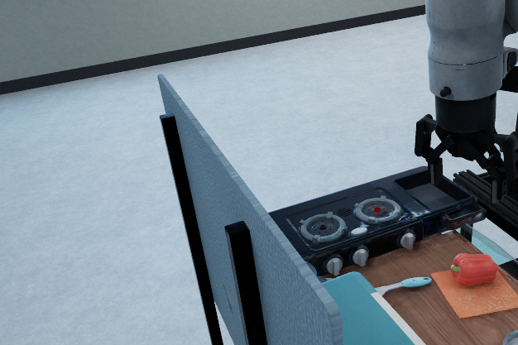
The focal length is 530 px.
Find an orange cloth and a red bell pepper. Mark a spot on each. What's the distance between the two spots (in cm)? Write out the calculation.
Orange cloth: pixel (491, 292), depth ≈ 81.9 cm
Red bell pepper: pixel (486, 269), depth ≈ 82.0 cm
Gap across the image ≈ 3.7 cm
Depth gap = 82.0 − 81.9 = 0.1 cm
Total distance = √(gap across the image² + depth gap²) = √(3.7² + 0.1²) = 3.7 cm
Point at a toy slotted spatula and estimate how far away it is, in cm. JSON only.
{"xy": [402, 284], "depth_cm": 83.7}
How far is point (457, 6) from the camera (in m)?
0.57
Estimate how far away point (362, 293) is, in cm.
61.7
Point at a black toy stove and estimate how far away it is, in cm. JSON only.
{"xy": [395, 208], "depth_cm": 96.9}
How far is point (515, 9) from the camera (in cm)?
58.9
